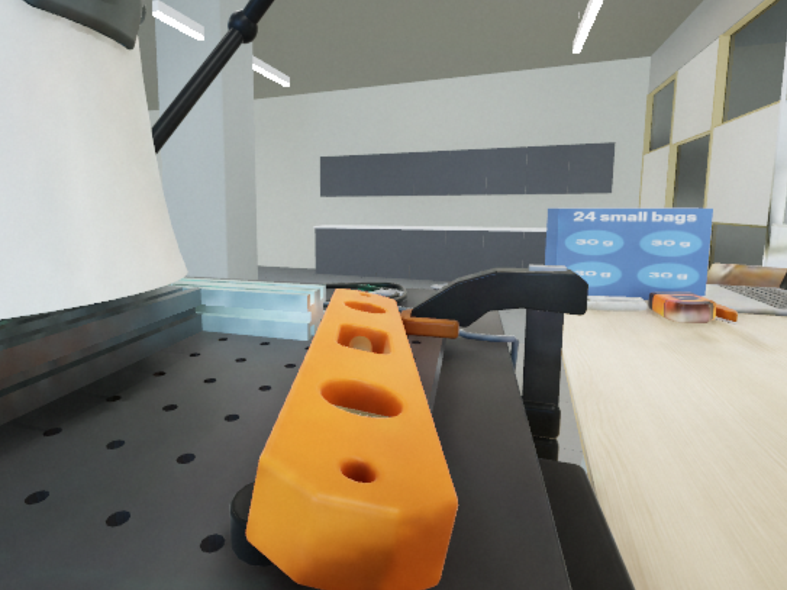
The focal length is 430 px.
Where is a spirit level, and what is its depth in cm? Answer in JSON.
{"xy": [348, 490], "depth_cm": 7.2}
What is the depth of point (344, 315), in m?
0.19
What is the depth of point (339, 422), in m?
0.10
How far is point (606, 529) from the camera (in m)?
0.14
